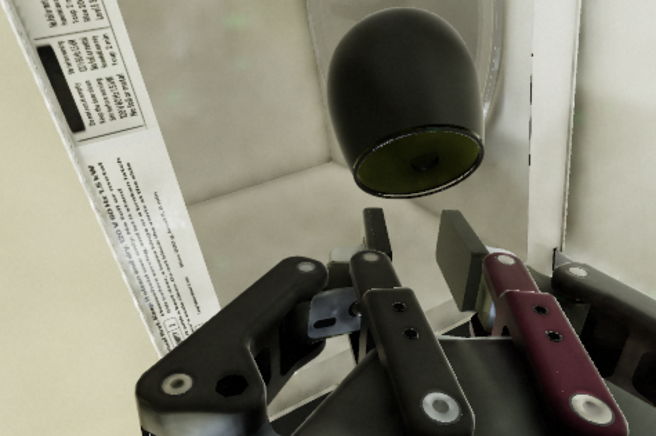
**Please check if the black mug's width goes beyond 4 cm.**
yep

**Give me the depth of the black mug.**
Depth: 26.0 cm.

